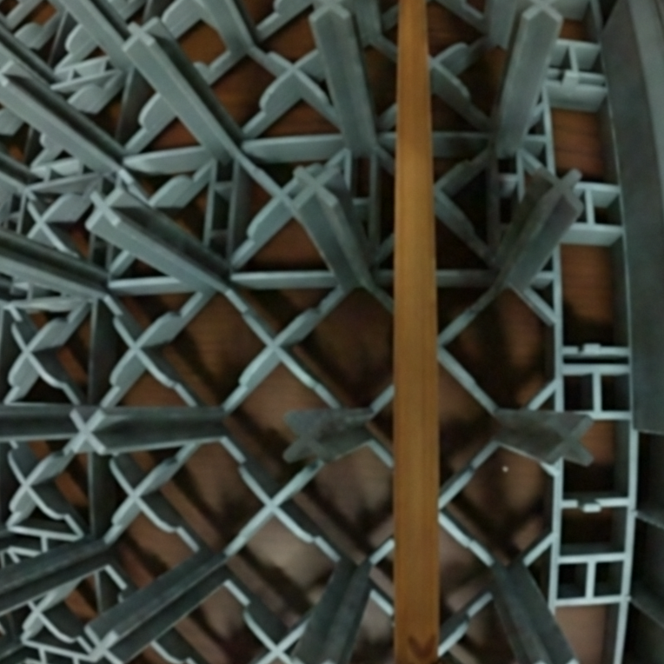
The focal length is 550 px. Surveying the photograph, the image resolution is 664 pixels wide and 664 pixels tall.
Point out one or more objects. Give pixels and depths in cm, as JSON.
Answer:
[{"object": "wooden chopstick", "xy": [410, 600], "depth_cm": 8.3}]

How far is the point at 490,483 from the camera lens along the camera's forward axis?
191mm

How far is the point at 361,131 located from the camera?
0.621ft

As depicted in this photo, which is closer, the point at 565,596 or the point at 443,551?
the point at 565,596

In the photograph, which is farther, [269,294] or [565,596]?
[269,294]

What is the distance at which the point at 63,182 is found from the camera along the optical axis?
221 millimetres

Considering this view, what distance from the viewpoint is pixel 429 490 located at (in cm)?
8.8

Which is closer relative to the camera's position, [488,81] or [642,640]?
[642,640]

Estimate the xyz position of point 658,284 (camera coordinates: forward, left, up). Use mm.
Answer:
(149, -99, 17)

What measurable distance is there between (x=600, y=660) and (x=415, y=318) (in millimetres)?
175

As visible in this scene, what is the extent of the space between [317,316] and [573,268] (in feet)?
0.323

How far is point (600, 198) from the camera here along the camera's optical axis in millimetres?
189

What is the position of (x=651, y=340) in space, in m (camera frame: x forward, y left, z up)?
(0.154, -0.100, -0.001)

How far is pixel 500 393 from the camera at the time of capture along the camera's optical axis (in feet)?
0.640

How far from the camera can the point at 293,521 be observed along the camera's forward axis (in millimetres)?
174

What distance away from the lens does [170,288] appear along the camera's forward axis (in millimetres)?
213

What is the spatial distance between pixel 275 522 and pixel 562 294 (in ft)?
0.459

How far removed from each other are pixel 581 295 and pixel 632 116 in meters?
0.071
